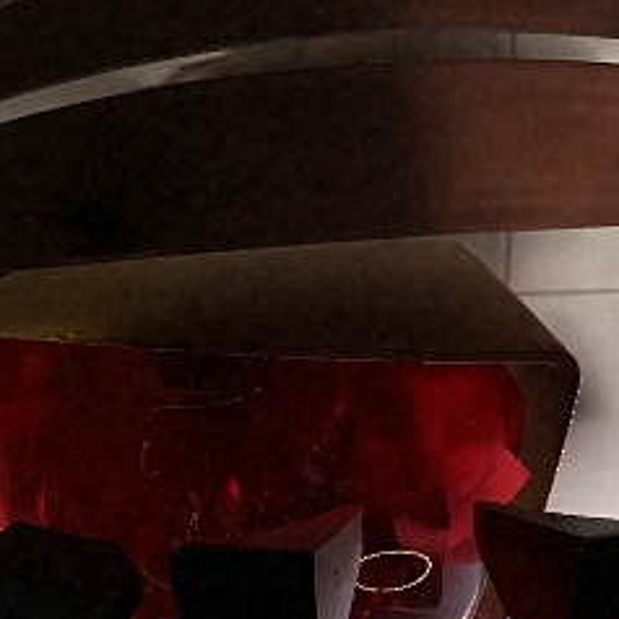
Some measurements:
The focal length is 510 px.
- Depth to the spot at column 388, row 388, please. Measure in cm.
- 18.9 centimetres
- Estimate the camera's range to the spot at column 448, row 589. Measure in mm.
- 192 millimetres
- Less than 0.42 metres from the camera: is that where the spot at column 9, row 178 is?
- Yes
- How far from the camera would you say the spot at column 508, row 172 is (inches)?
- 6.1 inches
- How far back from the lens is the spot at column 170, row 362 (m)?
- 0.187 metres
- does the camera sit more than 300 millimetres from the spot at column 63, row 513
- No
